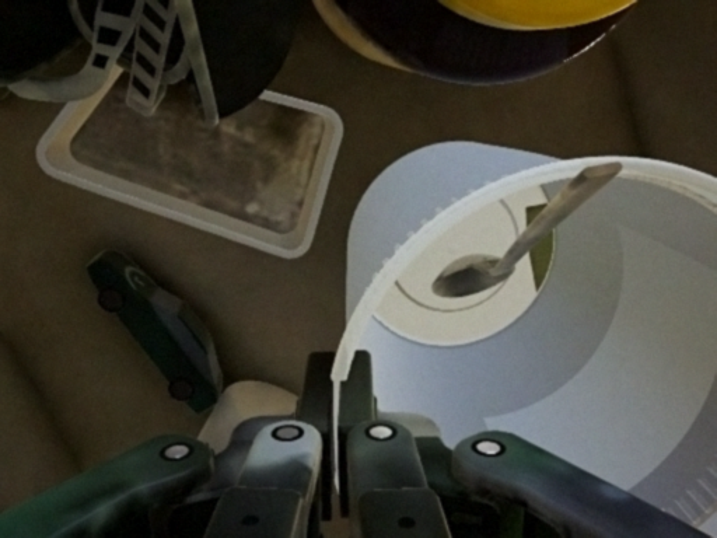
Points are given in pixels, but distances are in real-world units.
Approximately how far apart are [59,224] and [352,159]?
11.6cm

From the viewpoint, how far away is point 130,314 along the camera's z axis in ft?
0.869

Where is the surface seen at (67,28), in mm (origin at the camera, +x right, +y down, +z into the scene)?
(-95, -79, 238)

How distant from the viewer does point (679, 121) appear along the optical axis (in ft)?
0.833

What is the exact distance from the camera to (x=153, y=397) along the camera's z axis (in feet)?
1.000

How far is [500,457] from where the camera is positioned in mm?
119

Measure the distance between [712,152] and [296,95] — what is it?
147mm

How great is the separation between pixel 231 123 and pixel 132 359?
4.17 inches

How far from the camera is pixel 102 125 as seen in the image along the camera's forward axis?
268 millimetres

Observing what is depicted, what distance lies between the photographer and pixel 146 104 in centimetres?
24.2

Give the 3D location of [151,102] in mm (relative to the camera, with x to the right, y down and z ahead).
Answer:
(-69, -55, 241)

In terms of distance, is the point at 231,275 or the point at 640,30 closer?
the point at 640,30

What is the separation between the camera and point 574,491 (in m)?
0.110

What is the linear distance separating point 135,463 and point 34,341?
0.198 meters

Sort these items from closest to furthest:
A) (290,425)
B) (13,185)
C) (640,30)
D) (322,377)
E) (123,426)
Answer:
1. (290,425)
2. (322,377)
3. (640,30)
4. (13,185)
5. (123,426)

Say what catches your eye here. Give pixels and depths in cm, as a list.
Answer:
- spoon (570,198): 14.7 cm
- toy car (119,275): 26.4 cm

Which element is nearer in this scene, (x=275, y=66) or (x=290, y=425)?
(x=290, y=425)

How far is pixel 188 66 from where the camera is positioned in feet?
0.772
